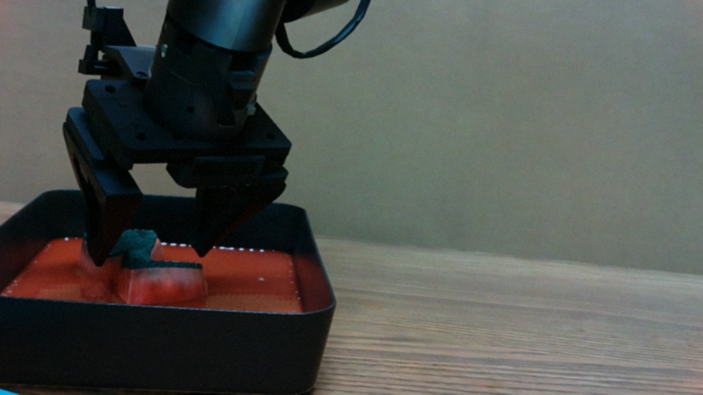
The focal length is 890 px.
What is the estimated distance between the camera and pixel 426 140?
75.5 cm

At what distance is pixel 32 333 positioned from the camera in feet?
1.275

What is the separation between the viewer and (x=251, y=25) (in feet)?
1.421

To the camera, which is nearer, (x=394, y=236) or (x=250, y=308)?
(x=250, y=308)

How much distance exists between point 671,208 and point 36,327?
21.43 inches

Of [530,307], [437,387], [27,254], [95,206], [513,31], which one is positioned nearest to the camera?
[437,387]

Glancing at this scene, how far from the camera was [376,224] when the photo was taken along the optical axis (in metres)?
0.771

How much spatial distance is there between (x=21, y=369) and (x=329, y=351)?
0.162 meters

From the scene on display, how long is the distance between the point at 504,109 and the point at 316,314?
393mm

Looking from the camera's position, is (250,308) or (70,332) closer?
(70,332)

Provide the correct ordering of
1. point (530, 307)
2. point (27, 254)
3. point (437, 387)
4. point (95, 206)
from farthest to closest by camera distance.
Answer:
point (530, 307), point (27, 254), point (95, 206), point (437, 387)

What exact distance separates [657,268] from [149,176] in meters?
0.446

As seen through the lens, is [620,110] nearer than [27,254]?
No

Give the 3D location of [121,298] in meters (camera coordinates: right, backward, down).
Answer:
(-0.132, -0.509, 0.058)

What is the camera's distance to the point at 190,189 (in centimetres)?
78.0

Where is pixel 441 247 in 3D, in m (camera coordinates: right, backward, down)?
(0.078, -0.769, 0.043)

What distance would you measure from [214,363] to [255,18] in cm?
16.6

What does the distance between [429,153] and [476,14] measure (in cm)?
12.2

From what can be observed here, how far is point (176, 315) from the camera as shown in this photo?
0.392m

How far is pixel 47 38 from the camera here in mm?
766

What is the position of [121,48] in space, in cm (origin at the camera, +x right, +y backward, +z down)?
(-13.3, -51.3, -8.6)

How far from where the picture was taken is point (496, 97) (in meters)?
0.744

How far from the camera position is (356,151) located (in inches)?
29.98
